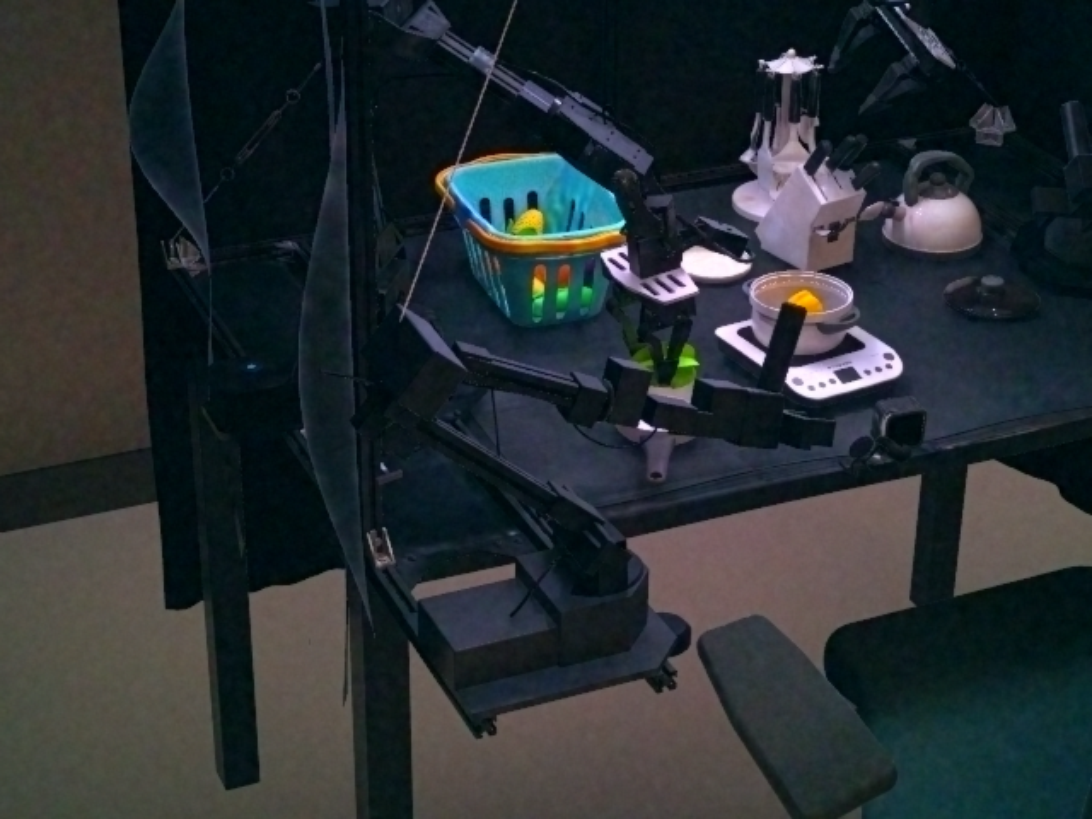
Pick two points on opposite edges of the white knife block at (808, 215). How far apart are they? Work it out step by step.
Physical span ≈ 10.7 cm
Opposite edges: (769, 207), (854, 225)
Span in pixels = √((854 − 769)² + (225 − 207)²) = 87 px
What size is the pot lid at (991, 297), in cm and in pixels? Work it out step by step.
Physical span ≈ 11.6 cm
Opposite edges: (941, 297), (1039, 297)
Span in pixels = 1039 − 941 = 98 px
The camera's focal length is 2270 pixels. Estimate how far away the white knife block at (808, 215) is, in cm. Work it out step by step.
Depth = focal length × physical span / span in pixels = 2270 × 10.7 / 87 = 279.2 cm
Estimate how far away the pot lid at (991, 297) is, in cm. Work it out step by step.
Depth = focal length × physical span / span in pixels = 2270 × 11.6 / 98 = 268.7 cm
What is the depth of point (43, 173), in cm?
347.6
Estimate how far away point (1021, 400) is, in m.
2.504
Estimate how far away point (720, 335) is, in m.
2.564
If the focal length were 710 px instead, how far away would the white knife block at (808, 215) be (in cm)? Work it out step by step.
Depth = focal length × physical span / span in pixels = 710 × 10.7 / 87 = 87.3 cm
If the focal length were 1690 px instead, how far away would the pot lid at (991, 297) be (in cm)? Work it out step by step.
Depth = focal length × physical span / span in pixels = 1690 × 11.6 / 98 = 200.0 cm
